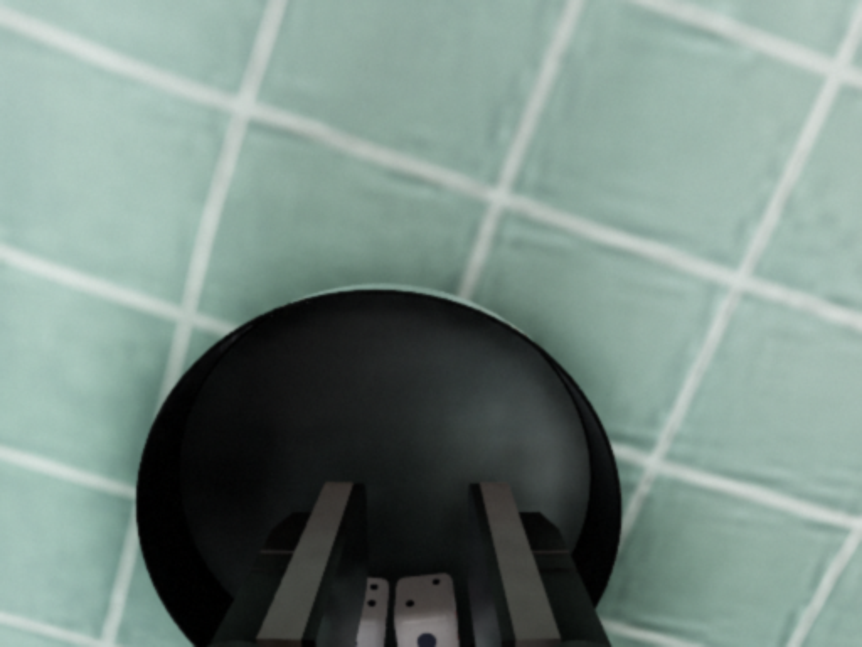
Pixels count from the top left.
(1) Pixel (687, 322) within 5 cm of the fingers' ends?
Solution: No.
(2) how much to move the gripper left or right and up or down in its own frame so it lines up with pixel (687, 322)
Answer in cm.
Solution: Right 5.1 cm, up 3.7 cm.
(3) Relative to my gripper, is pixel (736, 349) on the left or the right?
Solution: Right.
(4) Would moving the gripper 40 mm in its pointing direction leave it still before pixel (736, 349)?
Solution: No.
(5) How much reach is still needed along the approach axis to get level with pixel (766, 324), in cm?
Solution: 1.7 cm.
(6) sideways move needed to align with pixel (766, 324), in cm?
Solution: Right 6.6 cm.
